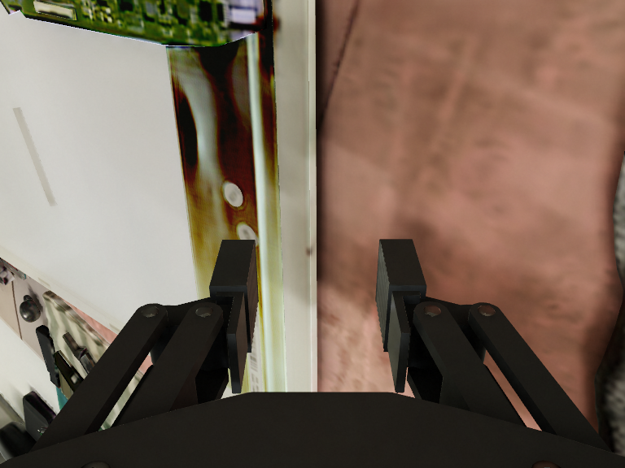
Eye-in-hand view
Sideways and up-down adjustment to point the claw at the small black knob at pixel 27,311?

18.9 cm to the left, 15.2 cm down

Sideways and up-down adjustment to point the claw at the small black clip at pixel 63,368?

15.1 cm to the left, 16.3 cm down

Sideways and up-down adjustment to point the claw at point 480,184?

4.0 cm to the right, 1.8 cm up

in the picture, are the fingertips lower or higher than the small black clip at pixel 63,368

higher

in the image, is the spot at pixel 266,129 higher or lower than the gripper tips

higher

